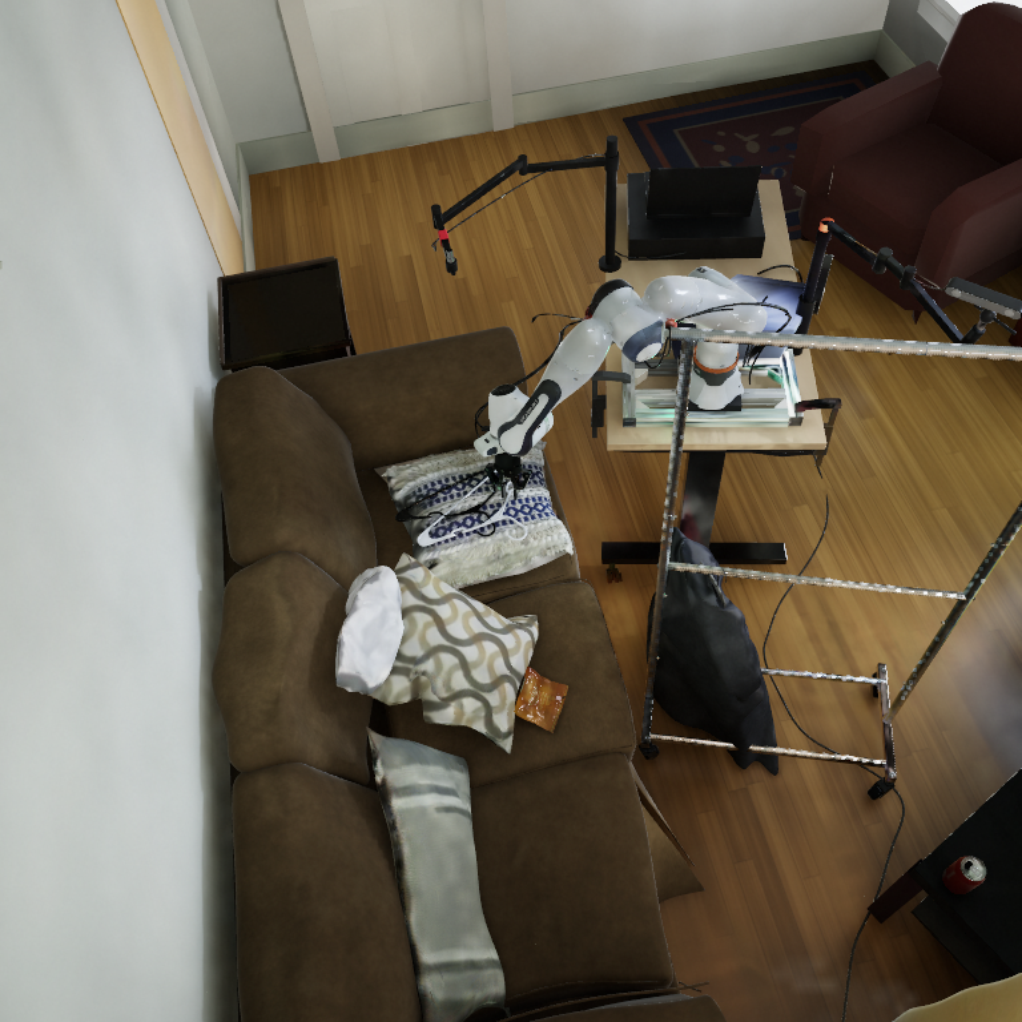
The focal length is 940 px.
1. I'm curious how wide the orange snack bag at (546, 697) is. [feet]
0.4 feet
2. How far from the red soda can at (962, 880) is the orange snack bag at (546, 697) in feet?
3.5 feet
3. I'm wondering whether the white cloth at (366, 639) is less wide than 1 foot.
yes
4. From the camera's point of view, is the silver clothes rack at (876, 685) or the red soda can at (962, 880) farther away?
the silver clothes rack
